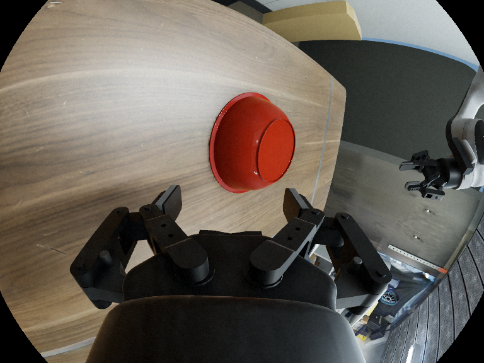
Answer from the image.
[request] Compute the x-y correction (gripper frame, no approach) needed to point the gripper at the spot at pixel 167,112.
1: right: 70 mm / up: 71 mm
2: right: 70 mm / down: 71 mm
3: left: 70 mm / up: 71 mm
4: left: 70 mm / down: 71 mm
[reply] 3
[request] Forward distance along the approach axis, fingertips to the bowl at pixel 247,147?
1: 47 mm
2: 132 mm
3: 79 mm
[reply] 3
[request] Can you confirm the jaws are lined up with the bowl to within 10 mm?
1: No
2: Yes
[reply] 1
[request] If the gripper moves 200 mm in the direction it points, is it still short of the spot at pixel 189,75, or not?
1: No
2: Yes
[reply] 1
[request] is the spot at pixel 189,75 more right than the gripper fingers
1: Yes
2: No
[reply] 2
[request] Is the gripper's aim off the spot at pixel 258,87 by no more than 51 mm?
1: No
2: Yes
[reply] 1
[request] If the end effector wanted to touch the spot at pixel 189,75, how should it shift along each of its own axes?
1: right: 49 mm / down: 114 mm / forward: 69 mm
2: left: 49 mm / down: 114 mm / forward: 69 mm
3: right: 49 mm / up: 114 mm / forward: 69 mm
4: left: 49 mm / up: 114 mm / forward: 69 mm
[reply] 4
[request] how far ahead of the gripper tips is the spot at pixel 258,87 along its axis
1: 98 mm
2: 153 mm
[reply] 2
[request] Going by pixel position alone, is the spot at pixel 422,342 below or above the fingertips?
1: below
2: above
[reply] 1
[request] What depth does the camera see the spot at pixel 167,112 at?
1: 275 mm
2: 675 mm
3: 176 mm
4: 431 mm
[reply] 3
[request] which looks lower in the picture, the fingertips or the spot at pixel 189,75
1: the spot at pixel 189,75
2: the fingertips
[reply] 2
